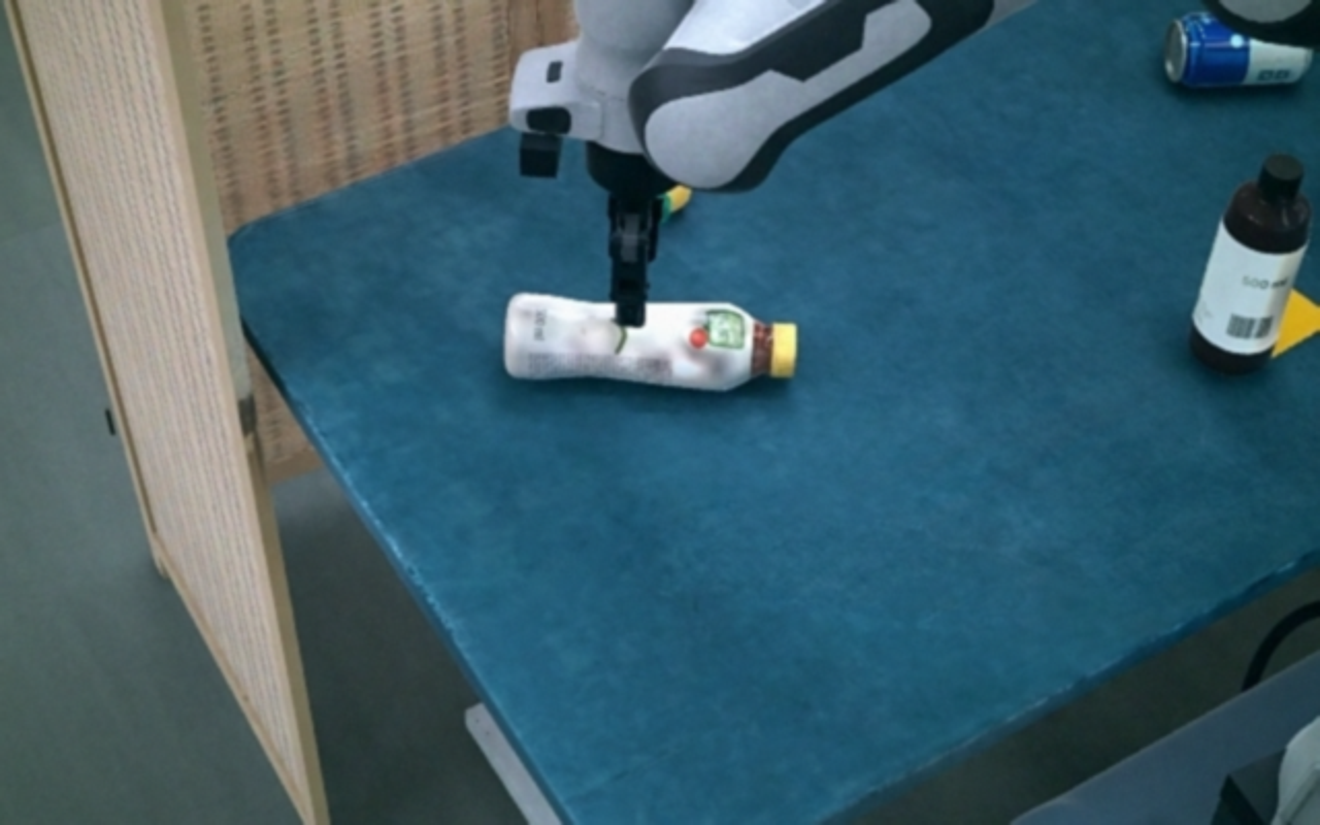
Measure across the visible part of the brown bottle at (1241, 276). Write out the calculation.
Physical size ~ 6.5 cm
Edges: (1206, 265), (1290, 291)
Size in the image = sqrt((1290 - 1206)**2 + (291 - 265)**2) = 88 px
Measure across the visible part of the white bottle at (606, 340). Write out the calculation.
Physical size ~ 20.4 cm
Edges: (505, 335), (773, 349)
Size in the image = sqrt((773 - 505)**2 + (349 - 335)**2) = 268 px
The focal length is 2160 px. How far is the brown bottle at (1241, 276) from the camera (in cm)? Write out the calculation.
Depth = focal length * physical size / size in the image = 2160 * 6.5 / 88 = 159.5 cm
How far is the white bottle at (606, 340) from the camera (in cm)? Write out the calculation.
Depth = focal length * physical size / size in the image = 2160 * 20.4 / 268 = 164.4 cm
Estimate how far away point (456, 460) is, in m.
1.63
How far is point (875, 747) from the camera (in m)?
1.47
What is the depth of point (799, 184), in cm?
183.4
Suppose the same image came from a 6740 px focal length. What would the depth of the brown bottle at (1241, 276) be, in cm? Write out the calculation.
Depth = focal length * physical size / size in the image = 6740 * 6.5 / 88 = 497.8 cm
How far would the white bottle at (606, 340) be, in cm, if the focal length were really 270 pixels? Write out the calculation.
Depth = focal length * physical size / size in the image = 270 * 20.4 / 268 = 20.6 cm
